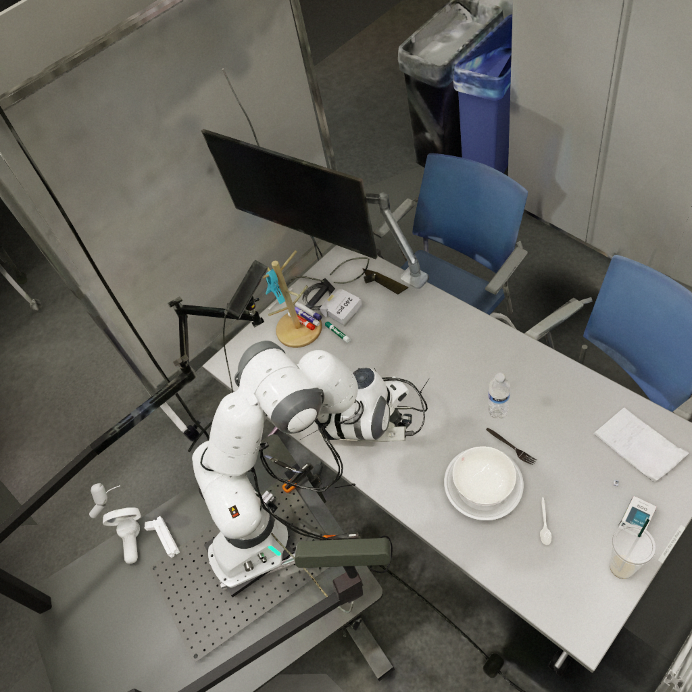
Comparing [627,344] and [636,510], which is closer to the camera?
[636,510]

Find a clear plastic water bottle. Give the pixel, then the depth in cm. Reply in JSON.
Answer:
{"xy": [500, 409], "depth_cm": 200.8}

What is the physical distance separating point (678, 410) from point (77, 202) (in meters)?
2.097

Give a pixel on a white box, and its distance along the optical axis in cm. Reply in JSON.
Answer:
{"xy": [347, 307], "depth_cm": 237.5}

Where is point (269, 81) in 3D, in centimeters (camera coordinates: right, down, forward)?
(-31.0, -107.8, 271.4)

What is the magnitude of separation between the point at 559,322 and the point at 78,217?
1.729m

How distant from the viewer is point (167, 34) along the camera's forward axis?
7.475ft

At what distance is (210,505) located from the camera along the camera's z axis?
4.948 ft

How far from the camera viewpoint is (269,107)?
278.0cm

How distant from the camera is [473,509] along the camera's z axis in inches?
74.72

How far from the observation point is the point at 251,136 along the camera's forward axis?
2.782 metres

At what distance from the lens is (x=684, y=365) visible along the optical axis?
210.1cm

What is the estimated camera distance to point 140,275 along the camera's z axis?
8.822 feet

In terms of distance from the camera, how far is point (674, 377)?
7.034ft

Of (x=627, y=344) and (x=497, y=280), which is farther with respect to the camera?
(x=497, y=280)

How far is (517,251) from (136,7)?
1572 mm

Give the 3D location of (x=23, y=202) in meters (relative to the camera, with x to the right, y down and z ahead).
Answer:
(-1.045, -0.465, 2.158)

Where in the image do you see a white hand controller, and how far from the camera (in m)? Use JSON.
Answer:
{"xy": [126, 521], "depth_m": 1.936}

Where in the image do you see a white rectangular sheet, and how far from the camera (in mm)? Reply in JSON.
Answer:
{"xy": [630, 432], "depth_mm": 1965}

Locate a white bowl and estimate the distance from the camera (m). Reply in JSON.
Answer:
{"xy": [486, 465], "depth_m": 1.954}

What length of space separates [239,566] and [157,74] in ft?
5.490

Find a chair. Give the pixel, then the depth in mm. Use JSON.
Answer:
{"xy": [469, 221], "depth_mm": 2702}

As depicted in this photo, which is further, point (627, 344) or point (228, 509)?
point (627, 344)
